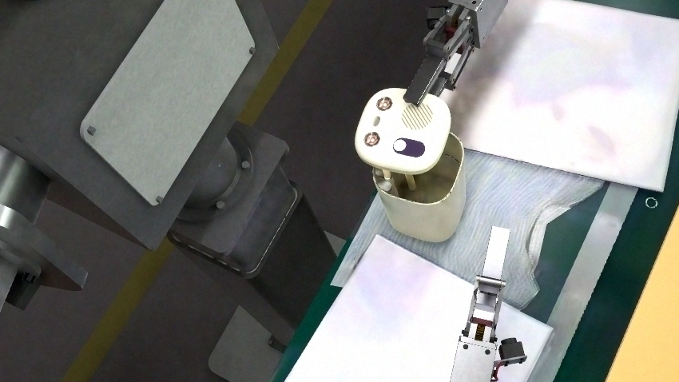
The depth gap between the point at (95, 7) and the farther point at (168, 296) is 1364 mm.
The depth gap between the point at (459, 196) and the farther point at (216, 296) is 900 mm.
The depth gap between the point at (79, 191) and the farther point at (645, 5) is 554 mm.
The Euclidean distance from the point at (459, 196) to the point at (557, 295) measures 195 mm.
